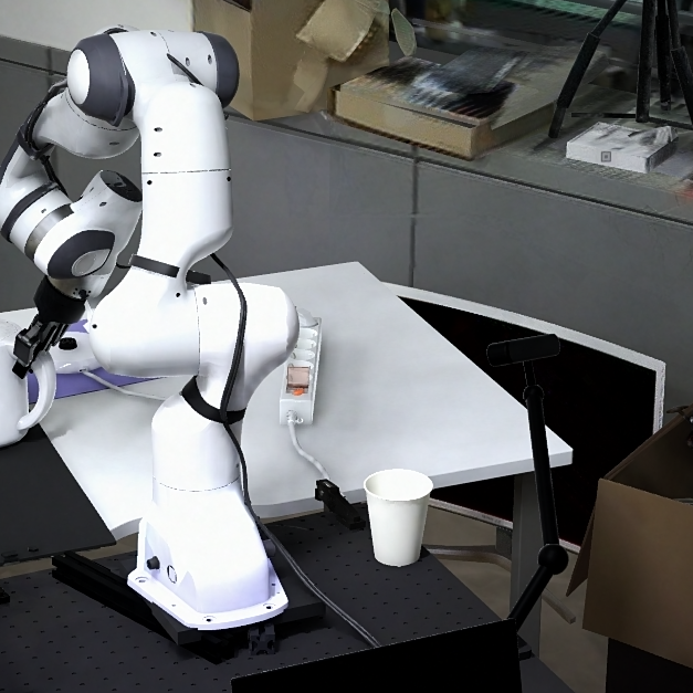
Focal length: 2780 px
Question: Estimate how far from the lens the purple mat at column 70, row 382 is. Use feet. No need to be exact. Leave out the unit.
Answer: 14

Question: what depth is the paper cup at column 396, row 501 at
Use feet. No need to be exact. Leave out the unit.
Answer: 12

Question: How much distance lies between the paper cup at column 396, row 501 and the white power strip at column 303, row 403, point to point in feet? No need to be exact. Leave out the unit.
Answer: 2

Question: what depth is the spot at pixel column 144, row 219 at
Use feet. No need to be exact. Leave out the unit.
Answer: 11

Question: Where along the depth axis is the white power strip at column 303, row 403, counting from the camera in feet? No need to be exact. Leave out the unit.
Answer: 13

Question: From this vantage point, how far off is the spot at pixel column 380, row 675 in feet? No need to be exact. Leave out the unit.
Answer: 10

